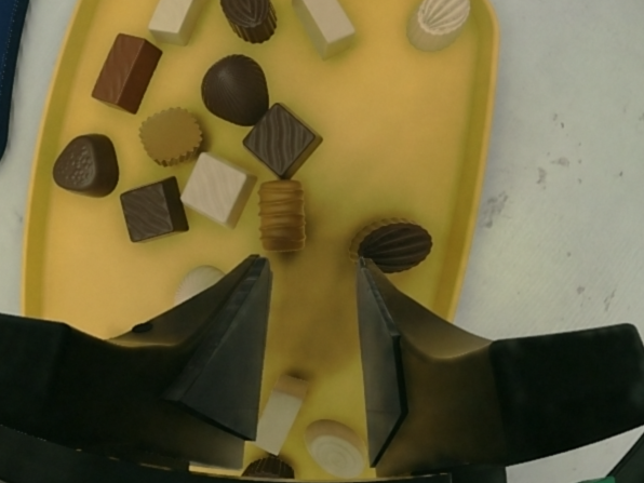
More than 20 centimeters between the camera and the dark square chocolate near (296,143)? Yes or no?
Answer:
No
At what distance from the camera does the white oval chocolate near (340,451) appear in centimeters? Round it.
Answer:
17
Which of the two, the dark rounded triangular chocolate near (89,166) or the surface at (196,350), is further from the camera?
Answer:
dark rounded triangular chocolate near (89,166)
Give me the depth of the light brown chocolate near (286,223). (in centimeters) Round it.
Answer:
16
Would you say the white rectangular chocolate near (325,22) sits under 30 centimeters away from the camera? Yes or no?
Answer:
Yes
